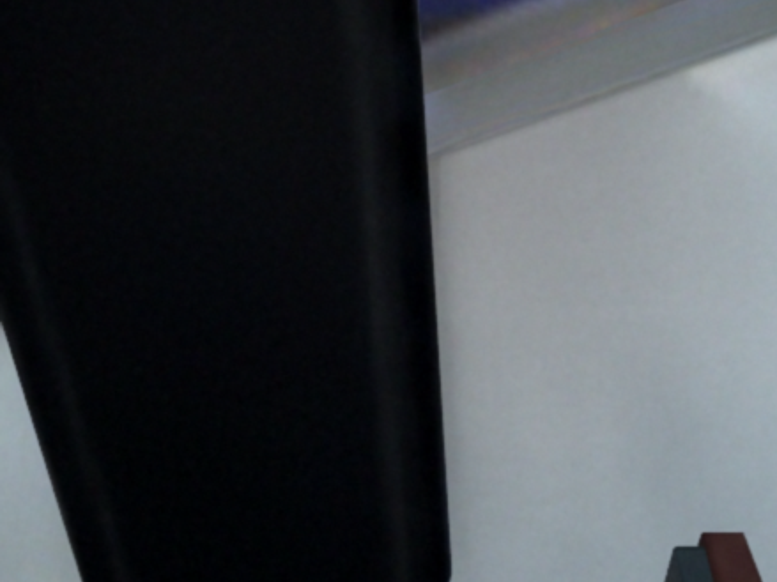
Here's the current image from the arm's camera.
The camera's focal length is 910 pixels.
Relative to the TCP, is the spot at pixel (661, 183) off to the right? Yes
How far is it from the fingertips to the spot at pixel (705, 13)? ~10.9 cm
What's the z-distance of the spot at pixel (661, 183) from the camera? ~13.6 cm
